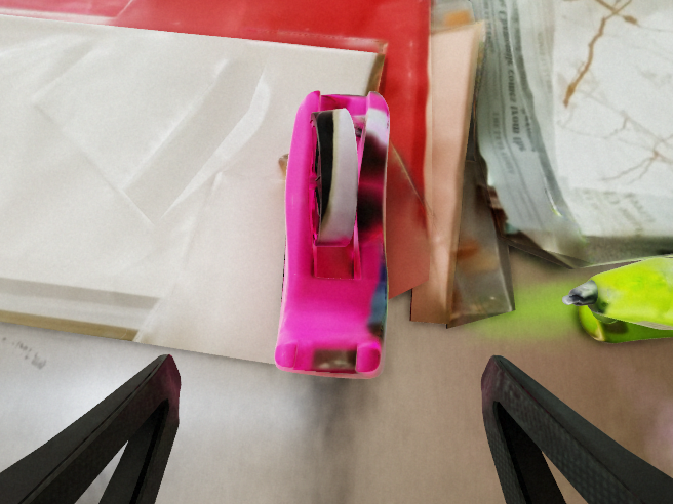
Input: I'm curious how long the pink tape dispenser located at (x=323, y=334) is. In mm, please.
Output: 192 millimeters
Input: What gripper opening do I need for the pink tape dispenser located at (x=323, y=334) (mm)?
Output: 66 millimeters
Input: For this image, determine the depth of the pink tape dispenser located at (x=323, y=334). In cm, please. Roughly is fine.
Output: 18 centimeters
